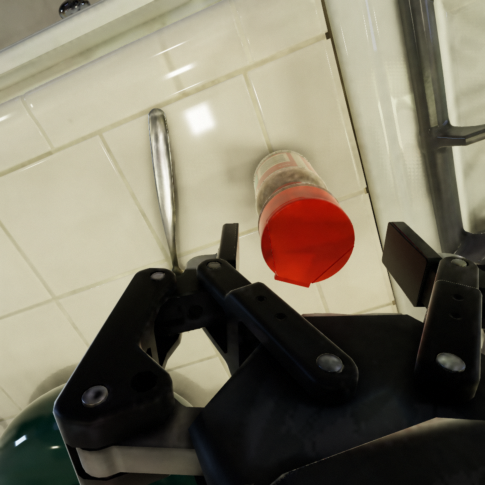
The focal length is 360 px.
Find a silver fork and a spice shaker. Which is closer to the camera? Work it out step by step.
Silver fork: pixel (167, 178), depth ≈ 26.4 cm
Spice shaker: pixel (307, 242), depth ≈ 16.5 cm
Depths: 16.5 < 26.4
Answer: spice shaker
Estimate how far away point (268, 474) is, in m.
0.062
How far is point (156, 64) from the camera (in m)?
0.237
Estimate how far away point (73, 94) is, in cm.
24.5
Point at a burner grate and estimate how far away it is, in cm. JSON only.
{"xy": [424, 33], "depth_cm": 22.8}
